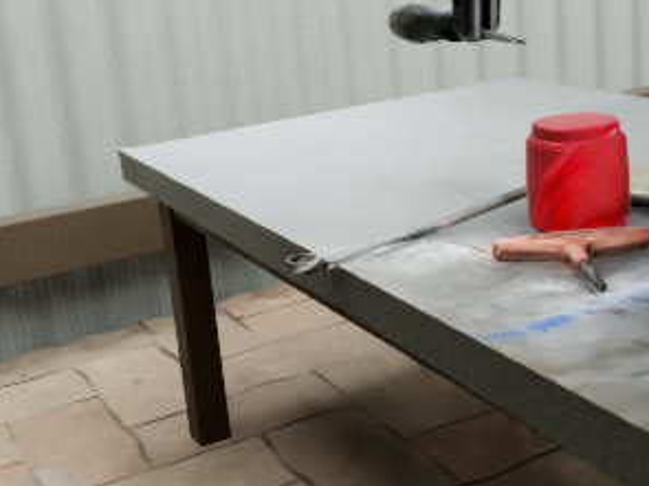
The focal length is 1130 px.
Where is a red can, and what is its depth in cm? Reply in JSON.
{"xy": [570, 196], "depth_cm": 72.8}
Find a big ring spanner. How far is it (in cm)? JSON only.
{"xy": [300, 260], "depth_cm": 71.9}
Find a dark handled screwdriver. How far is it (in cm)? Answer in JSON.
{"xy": [412, 20], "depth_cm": 90.0}
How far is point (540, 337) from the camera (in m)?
0.583
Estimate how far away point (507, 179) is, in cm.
90.2
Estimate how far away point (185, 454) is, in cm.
119.2
